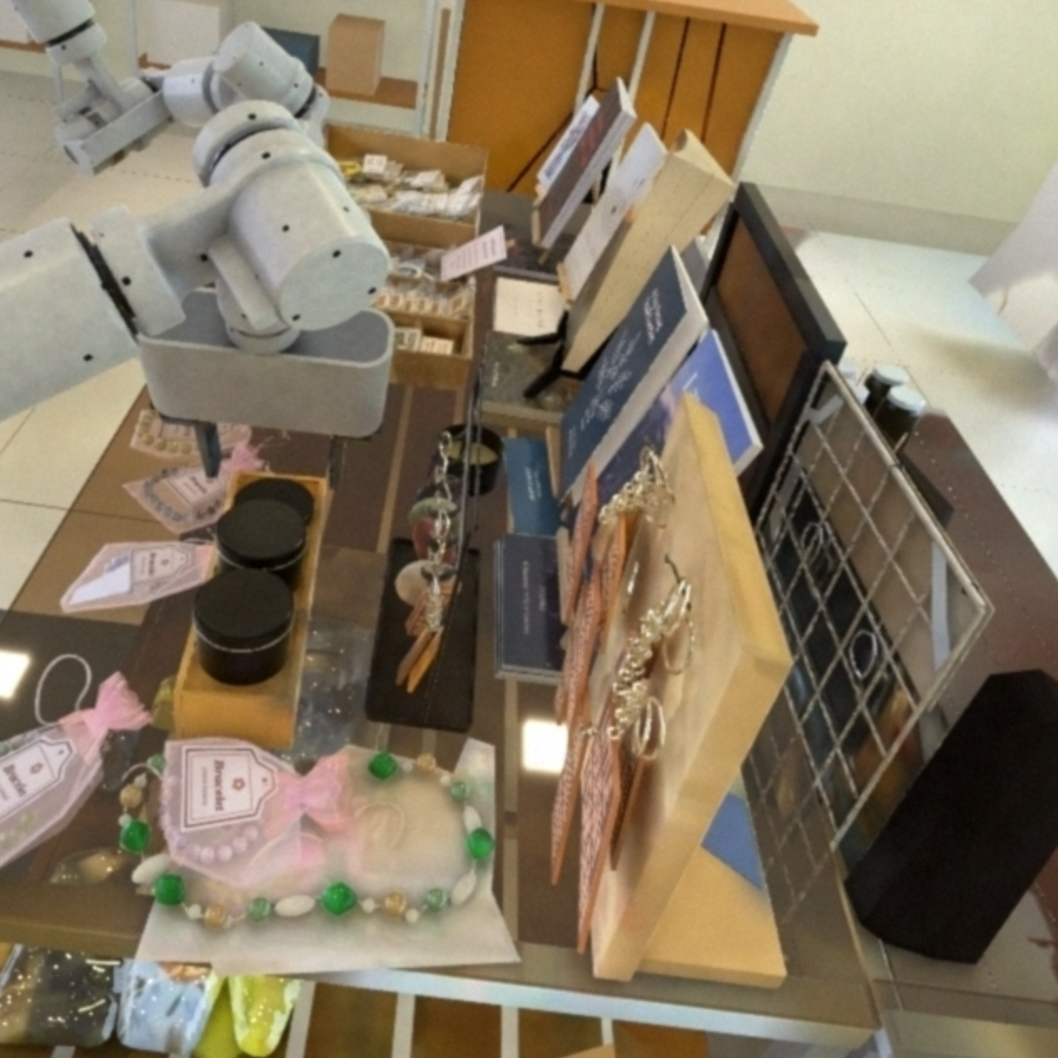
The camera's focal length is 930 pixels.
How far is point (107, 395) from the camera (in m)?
2.344
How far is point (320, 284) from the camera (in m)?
0.424
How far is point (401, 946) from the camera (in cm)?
54.4
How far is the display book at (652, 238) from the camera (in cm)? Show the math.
Real size ≈ 24.7 cm
Edge pixels: (561, 369), (711, 156)
Size in pixels = √((711 − 561)² + (369 − 156)²) = 261 px
Distance = focal length × real size / size in pixels = 930 × 24.7 / 261 = 88.0 cm
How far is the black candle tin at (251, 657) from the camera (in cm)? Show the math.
Real size ≈ 6.0 cm
Edge pixels: (197, 659), (289, 656)
Size in pixels = √((289 − 197)² + (659 − 656)²) = 92 px
Distance = focal length × real size / size in pixels = 930 × 6.0 / 92 = 60.7 cm
